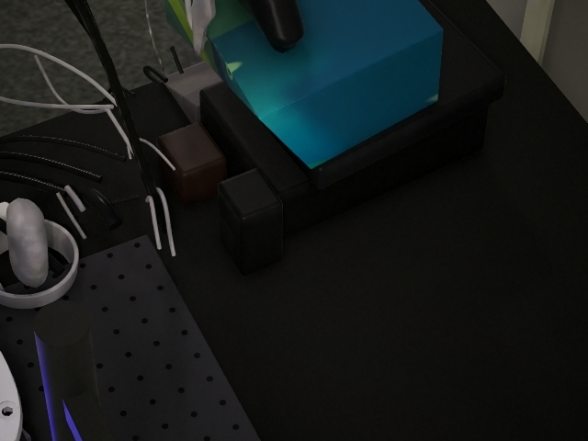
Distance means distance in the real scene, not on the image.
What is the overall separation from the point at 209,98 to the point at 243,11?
0.391ft

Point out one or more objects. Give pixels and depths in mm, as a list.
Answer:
- black adapter (254, 243): 1417 mm

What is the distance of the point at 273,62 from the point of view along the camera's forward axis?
1358mm

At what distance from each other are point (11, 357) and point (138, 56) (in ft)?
4.32

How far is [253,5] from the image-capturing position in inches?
53.19

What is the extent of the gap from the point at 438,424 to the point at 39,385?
32.7 cm

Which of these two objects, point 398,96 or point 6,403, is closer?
point 6,403

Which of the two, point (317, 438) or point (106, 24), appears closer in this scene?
point (317, 438)

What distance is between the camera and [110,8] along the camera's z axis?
8.884ft

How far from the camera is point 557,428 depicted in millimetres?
1360

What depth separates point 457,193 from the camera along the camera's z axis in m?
1.51

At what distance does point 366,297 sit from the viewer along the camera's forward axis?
1439mm

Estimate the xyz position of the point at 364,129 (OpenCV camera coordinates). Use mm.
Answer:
(59, -77, 1408)

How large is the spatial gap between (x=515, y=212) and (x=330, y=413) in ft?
0.89

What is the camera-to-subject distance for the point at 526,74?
5.257 ft

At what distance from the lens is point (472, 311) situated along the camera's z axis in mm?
1430

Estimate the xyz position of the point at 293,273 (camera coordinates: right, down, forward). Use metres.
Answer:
(0.000, 0.046, 1.454)

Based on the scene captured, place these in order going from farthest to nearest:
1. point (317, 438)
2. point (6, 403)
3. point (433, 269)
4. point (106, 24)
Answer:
point (106, 24) > point (433, 269) > point (317, 438) > point (6, 403)
